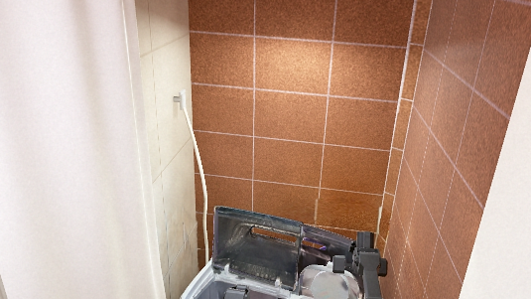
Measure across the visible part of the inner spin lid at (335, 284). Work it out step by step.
Actual span ≈ 24.7 cm
Endpoints: (299, 278), (360, 289)
Apparent span = √((360 - 299)² + (289 - 278)²) = 62 px
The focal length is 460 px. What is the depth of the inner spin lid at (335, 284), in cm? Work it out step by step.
Distance = focal length · actual span / apparent span = 460 · 24.7 / 62 = 183.3 cm
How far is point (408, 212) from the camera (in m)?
1.794
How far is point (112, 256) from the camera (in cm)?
115.3
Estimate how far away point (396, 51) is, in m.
1.804
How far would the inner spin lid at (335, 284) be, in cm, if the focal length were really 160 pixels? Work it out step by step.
Distance = focal length · actual span / apparent span = 160 · 24.7 / 62 = 63.7 cm
